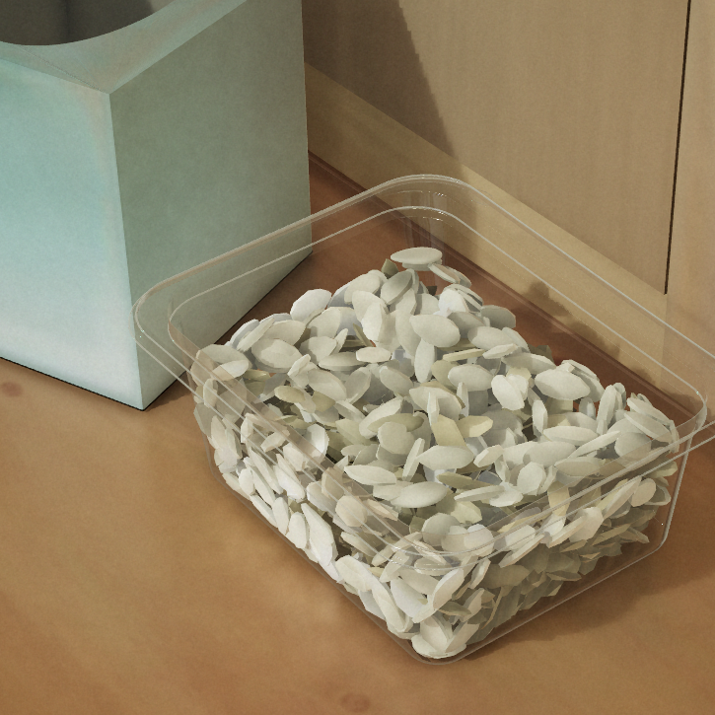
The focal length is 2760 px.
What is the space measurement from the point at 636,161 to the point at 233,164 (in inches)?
5.87

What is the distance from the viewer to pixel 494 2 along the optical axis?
3.198ft

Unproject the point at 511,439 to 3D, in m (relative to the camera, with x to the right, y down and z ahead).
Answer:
(0.051, 0.027, 0.913)

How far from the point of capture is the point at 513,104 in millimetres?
987

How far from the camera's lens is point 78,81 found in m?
0.919

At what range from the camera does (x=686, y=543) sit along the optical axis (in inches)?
36.46

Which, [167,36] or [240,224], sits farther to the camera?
[240,224]

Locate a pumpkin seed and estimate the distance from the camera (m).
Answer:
(423, 252), 0.975 m

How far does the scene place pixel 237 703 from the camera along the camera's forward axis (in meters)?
0.875

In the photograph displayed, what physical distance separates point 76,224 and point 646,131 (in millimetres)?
199

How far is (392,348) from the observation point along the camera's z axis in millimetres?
957

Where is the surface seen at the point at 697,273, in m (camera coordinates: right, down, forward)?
(0.116, -0.028, 0.938)

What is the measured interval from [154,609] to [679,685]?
0.572 ft

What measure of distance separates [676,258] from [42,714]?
10.43 inches

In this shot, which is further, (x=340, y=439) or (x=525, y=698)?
(x=340, y=439)

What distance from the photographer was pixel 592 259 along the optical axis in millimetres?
985

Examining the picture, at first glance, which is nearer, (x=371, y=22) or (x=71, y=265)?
(x=71, y=265)

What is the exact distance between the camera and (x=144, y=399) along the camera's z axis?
3.253 feet
